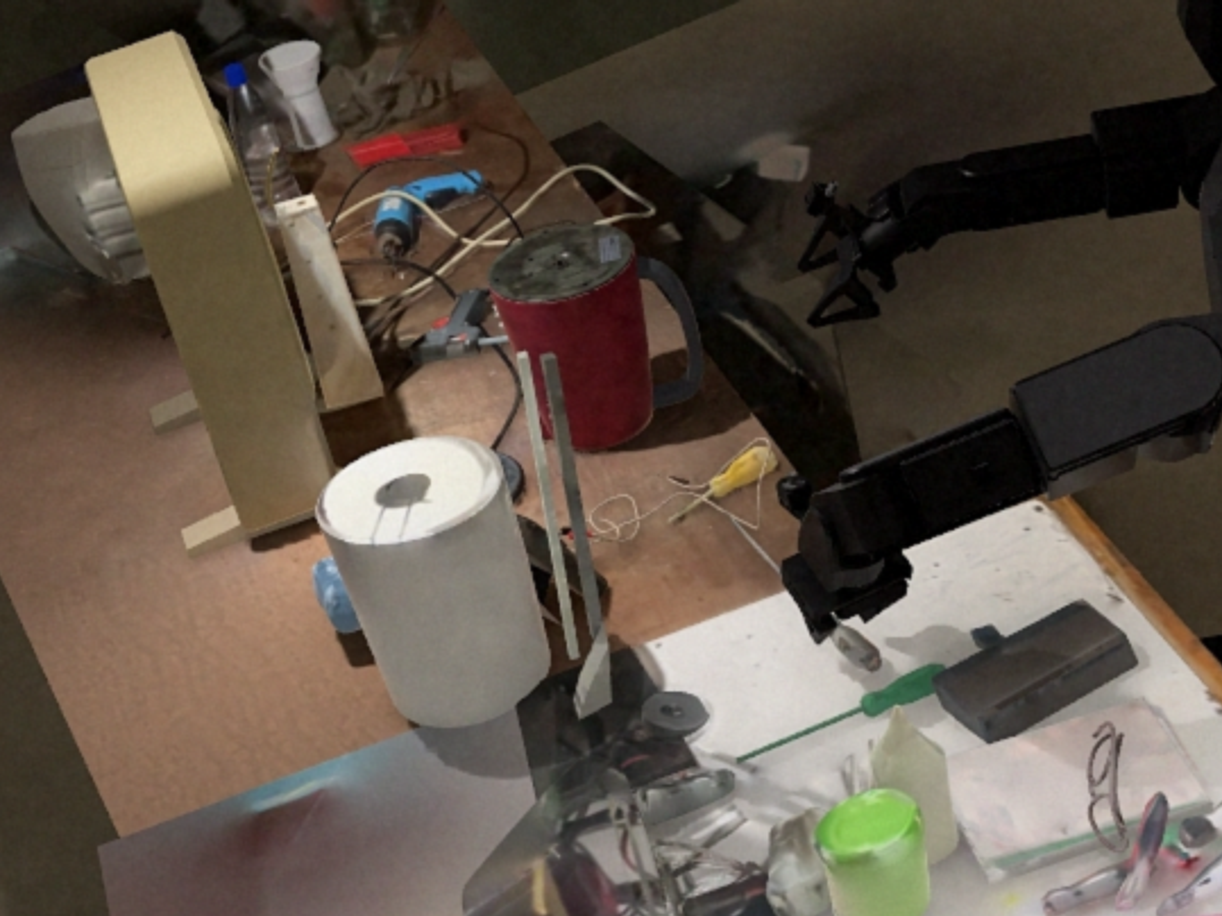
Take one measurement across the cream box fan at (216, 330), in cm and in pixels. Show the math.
True span ≈ 54.4 cm
Edges: (137, 43), (271, 530)
Apparent span = sqrt((271 - 137)^2 + (530 - 43)^2) = 505 px
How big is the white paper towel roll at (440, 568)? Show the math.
True span ≈ 27.2 cm
Edges: (390, 445), (500, 714)
Apparent span = sqrt((500 - 390)^2 + (714 - 445)^2) = 291 px
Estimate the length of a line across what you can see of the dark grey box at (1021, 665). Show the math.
True span ≈ 17.0 cm
Edges: (945, 710), (1105, 618)
Apparent span = sqrt((1105 - 945)^2 + (710 - 618)^2) = 185 px
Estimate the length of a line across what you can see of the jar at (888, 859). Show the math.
True span ≈ 7.9 cm
Edges: (827, 877), (924, 849)
Apparent span = sqrt((924 - 827)^2 + (877 - 849)^2) = 101 px
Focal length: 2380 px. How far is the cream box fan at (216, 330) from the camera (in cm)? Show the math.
Distance = focal length * true span / apparent span = 2380 * 54.4 / 505 = 256.4 cm
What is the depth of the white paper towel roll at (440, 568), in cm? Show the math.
Distance = focal length * true span / apparent span = 2380 * 27.2 / 291 = 222.5 cm
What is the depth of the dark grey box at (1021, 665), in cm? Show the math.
Distance = focal length * true span / apparent span = 2380 * 17.0 / 185 = 218.7 cm
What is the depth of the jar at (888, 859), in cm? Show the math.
Distance = focal length * true span / apparent span = 2380 * 7.9 / 101 = 186.2 cm
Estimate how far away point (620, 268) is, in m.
2.44
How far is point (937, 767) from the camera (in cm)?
188.9
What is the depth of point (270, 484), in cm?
249.3
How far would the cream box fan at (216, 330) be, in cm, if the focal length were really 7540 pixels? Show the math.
Distance = focal length * true span / apparent span = 7540 * 54.4 / 505 = 812.2 cm
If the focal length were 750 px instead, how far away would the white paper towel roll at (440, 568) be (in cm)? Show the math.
Distance = focal length * true span / apparent span = 750 * 27.2 / 291 = 70.1 cm
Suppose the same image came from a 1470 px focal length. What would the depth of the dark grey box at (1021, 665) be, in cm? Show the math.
Distance = focal length * true span / apparent span = 1470 * 17.0 / 185 = 135.1 cm
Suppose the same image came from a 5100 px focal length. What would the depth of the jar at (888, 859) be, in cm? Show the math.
Distance = focal length * true span / apparent span = 5100 * 7.9 / 101 = 398.9 cm
